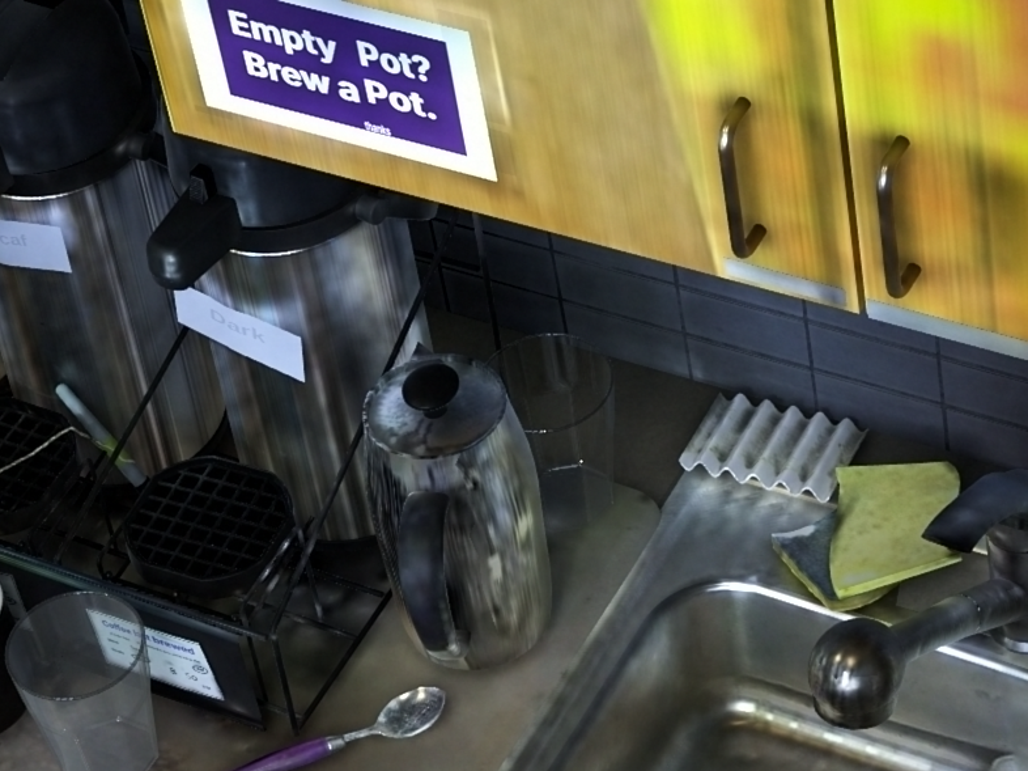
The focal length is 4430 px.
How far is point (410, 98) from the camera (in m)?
2.55
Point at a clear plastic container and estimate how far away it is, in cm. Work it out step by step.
Pixel: (93, 645)
Endpoints: (35, 720), (149, 661)
Apparent size = √((149 − 35)² + (720 − 661)²) = 128 px
Actual size ≈ 8.4 cm
Distance from the camera = focal length × actual size / apparent size = 4430 × 8.4 / 128 = 290.7 cm
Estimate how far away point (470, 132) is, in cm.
254.8
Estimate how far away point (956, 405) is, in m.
3.00
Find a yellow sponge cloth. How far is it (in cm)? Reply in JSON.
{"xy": [884, 551], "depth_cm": 295.6}
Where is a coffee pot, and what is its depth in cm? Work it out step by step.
Pixel: (423, 439)
Endpoints: (423, 345), (488, 668)
Apparent size = √((488 − 423)² + (668 − 345)²) = 329 px
Actual size ≈ 22.8 cm
Distance from the camera = focal length × actual size / apparent size = 4430 × 22.8 / 329 = 307.0 cm
